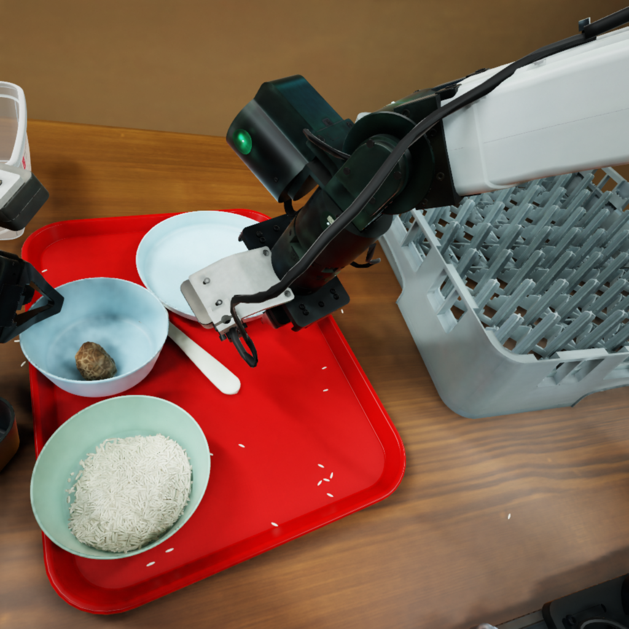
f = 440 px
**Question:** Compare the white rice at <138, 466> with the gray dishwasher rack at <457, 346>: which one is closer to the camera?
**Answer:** The white rice.

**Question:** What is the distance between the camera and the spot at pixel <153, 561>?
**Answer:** 12.8 in.

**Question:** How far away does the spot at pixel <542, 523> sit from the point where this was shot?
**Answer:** 16.7 in.

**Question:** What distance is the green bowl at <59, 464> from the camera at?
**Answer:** 13.1 in.

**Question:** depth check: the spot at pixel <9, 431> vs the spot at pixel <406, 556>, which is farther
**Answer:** The spot at pixel <406, 556>.

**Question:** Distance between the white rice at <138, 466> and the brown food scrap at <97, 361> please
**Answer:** 4.1 in.

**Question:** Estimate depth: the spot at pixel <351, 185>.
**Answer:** 9.9 in.

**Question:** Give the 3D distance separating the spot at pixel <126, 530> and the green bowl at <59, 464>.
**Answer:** 2.8 in.

